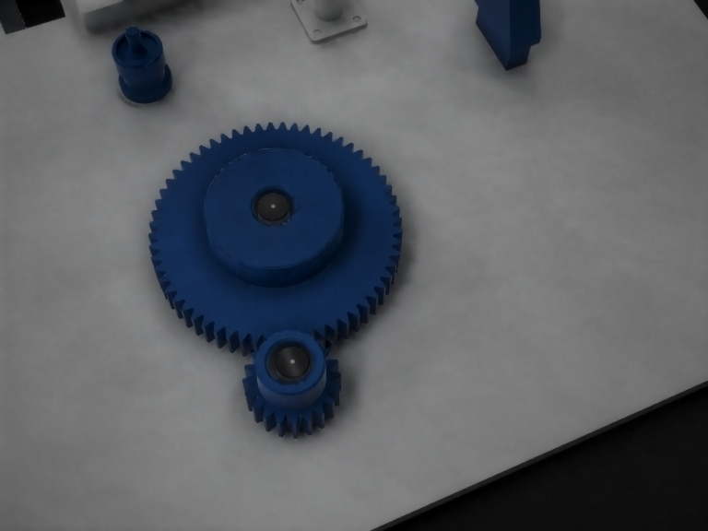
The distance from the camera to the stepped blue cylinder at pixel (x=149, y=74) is 27.3 cm.
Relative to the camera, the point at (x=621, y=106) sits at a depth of 28.5 cm.
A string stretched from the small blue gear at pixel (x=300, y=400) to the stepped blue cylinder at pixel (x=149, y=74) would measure 10.1 cm.
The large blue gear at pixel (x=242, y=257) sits 23.9 cm from the camera.
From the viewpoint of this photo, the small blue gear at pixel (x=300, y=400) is 22.8 cm away.
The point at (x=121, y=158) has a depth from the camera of 27.5 cm.
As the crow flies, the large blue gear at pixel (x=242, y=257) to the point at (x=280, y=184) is 2.1 cm.
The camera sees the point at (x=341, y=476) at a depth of 23.7 cm.
